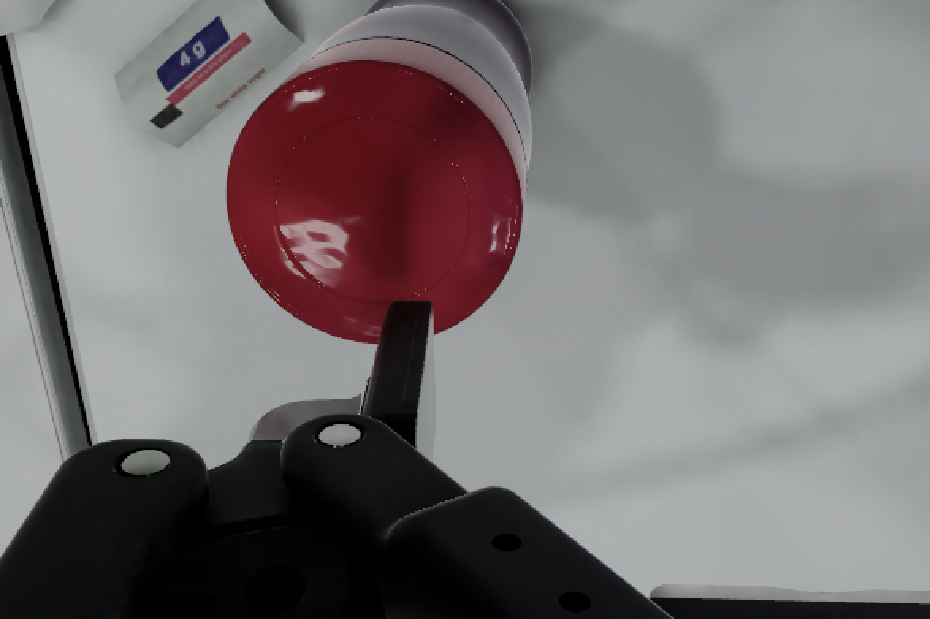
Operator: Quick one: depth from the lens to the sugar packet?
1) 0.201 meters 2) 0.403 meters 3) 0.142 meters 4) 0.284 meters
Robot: 4
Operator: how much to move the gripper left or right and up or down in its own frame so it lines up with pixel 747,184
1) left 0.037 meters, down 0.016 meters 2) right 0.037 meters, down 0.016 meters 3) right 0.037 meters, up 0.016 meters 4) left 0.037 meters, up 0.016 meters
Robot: 2
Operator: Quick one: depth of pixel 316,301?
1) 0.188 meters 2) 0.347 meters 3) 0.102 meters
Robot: 1
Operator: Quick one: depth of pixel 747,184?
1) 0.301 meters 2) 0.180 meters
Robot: 1
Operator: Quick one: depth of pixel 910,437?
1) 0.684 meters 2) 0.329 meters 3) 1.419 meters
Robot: 2
